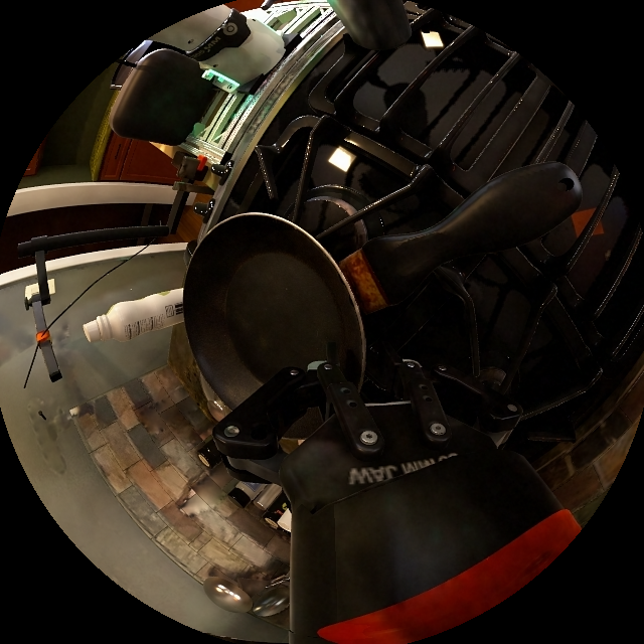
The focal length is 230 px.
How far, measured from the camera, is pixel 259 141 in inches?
8.93

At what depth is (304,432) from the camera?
0.190m

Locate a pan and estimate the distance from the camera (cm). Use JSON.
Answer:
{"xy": [251, 305], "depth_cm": 22.1}

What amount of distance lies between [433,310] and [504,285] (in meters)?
0.079

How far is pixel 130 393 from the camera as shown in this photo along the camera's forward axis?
0.371 meters

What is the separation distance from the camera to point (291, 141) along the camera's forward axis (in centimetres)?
19.1

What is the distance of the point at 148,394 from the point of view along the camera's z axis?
402 millimetres

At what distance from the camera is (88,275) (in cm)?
46.7

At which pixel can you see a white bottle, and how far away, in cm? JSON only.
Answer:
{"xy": [144, 319], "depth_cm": 24.0}

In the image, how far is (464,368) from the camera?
0.636 ft

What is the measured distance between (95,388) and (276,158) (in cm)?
57.9

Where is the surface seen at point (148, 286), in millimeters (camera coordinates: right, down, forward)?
(-596, -123, 624)

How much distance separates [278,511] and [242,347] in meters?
0.352

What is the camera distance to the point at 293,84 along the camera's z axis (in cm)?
18.1

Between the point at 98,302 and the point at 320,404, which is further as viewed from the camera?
the point at 98,302

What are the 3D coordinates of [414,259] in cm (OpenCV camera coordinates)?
(4.7, -3.2, 10.8)

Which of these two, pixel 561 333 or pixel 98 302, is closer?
pixel 561 333

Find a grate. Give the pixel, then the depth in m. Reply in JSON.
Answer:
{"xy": [451, 281], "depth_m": 0.140}

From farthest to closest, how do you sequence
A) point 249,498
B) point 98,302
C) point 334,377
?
point 98,302, point 249,498, point 334,377

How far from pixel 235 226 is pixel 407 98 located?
182 millimetres
